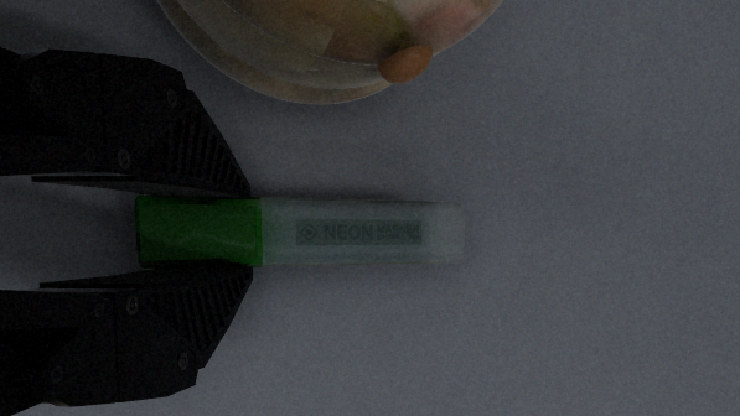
(1) Can you tell me how I should move the hand, sideways, vertically and forward or back, to get to the highlighter pen at pixel 419,242, in m?
Solution: 0.067 metres to the right; 0.004 metres down; 0.025 metres forward
